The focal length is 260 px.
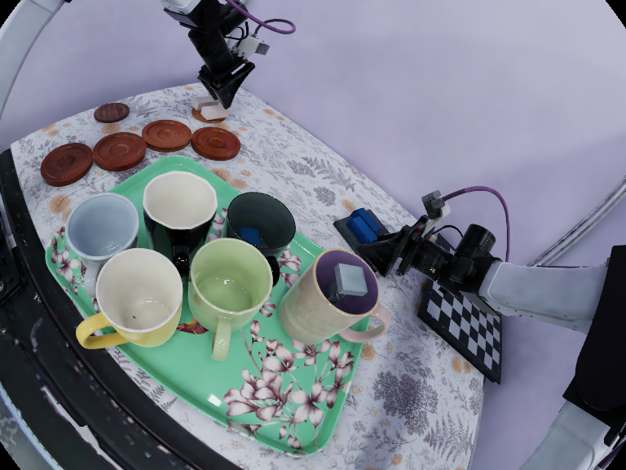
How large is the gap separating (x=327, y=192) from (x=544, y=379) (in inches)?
26.41

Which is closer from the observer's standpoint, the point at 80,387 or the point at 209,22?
the point at 80,387

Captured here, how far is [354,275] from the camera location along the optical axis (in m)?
0.274

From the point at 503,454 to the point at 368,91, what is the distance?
91.3 centimetres

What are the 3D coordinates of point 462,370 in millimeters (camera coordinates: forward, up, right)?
(433, -286, 318)

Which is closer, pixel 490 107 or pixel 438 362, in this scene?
pixel 438 362

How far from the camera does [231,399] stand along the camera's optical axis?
0.245 m

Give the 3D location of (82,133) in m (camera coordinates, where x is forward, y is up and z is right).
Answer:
(0.351, 0.208, -0.473)

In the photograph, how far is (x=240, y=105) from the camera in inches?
26.04

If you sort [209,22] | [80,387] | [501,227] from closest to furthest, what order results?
[80,387]
[209,22]
[501,227]

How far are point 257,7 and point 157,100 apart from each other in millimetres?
421

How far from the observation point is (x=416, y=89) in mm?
532

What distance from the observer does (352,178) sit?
2.206 ft

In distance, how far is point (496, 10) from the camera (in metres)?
0.320

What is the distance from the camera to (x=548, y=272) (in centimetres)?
18.9

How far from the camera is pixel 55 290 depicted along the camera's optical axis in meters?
0.213

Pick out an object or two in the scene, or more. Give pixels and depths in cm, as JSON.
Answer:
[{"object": "brown coaster", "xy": [116, 157], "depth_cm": 35.6}, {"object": "light green cup", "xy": [224, 283], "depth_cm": 32.8}, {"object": "pink cup", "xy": [323, 318], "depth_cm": 26.5}, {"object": "blue toy brick", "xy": [362, 211], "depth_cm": 53.3}, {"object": "yellow cup", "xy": [126, 290], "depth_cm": 22.7}]

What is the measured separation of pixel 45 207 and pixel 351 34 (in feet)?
2.466
